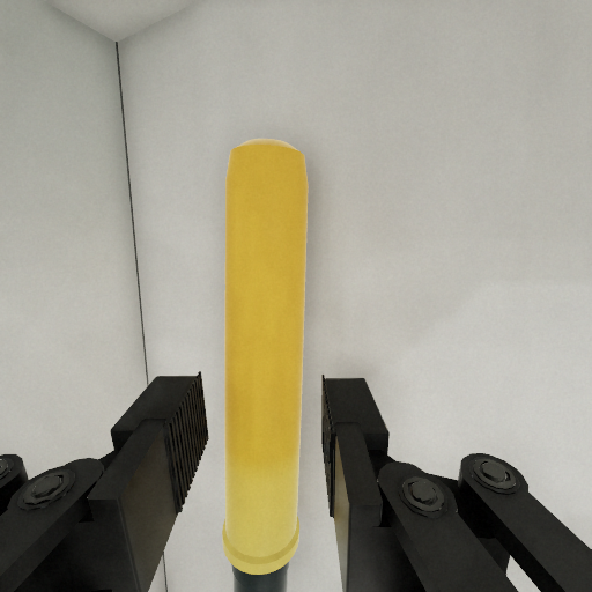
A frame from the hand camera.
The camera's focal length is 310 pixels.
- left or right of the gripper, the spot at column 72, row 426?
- Left
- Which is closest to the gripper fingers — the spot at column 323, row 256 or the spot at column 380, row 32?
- The spot at column 323, row 256
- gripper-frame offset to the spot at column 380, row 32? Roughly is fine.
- Right: 0.02 meters, then up: 0.07 meters, then forward: 0.01 meters
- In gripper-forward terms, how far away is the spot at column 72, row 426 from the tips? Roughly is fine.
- 0.02 meters
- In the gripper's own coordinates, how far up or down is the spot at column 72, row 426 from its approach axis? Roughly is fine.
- Down: 0.02 meters
